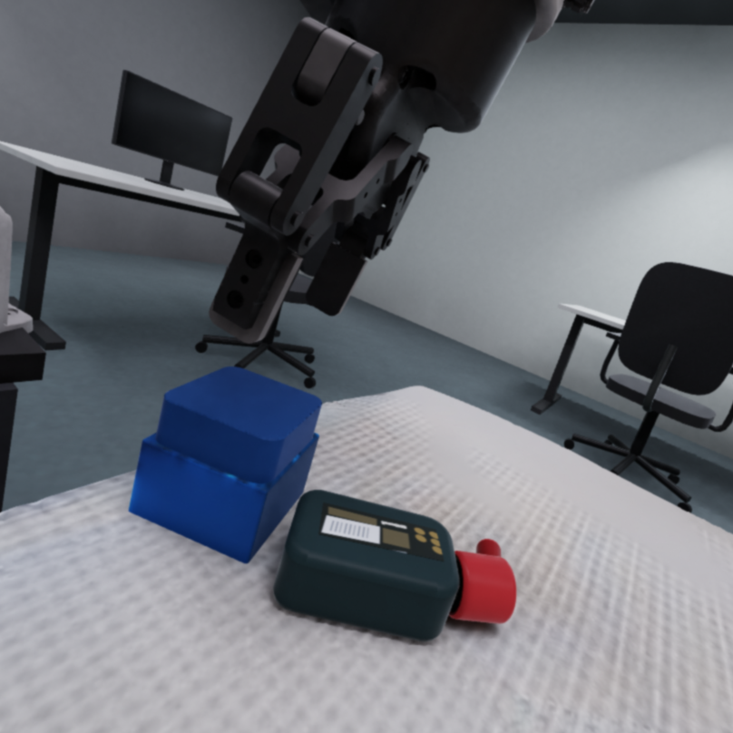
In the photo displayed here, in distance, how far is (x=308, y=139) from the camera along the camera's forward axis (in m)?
0.120

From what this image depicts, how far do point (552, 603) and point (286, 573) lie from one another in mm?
144

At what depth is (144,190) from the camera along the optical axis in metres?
1.841

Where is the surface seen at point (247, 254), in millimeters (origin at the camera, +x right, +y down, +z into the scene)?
(-40, -40, 150)

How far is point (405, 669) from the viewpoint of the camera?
0.184 m

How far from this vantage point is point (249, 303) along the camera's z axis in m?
0.153

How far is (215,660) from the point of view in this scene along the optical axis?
6.70 inches

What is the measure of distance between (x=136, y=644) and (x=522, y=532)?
0.712 ft

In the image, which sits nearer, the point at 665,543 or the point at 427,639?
the point at 427,639

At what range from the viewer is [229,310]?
0.157m

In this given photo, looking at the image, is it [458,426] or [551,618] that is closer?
[551,618]

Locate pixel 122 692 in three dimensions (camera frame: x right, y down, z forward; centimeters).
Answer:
(-7.4, 9.9, 15.5)

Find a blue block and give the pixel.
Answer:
[249, 445]

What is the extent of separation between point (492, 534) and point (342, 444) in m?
0.119

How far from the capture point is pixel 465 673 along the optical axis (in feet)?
0.621

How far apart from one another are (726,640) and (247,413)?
0.287 metres

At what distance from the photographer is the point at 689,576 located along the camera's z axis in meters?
0.292

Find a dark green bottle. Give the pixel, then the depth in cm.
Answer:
[370, 573], 18.6 cm

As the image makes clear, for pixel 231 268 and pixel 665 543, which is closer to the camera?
pixel 231 268
